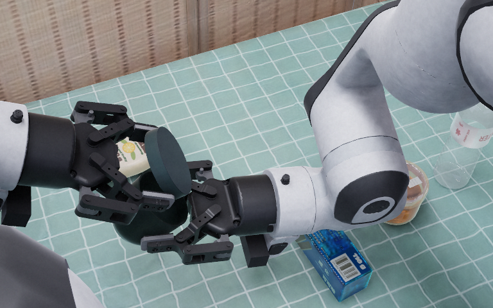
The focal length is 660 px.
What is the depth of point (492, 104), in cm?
41.1
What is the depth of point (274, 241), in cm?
84.4
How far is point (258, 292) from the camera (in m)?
0.940
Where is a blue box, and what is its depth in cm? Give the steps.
Location: (329, 249)
Edge pixels: (317, 272), (354, 245)
Apparent size = sqrt((354 - 317)**2 + (272 - 245)**2) = 46 px
Actual size ~ 6.7 cm
Depth = focal length * actual size / apparent size = 660 * 6.7 / 46 = 96.1 cm
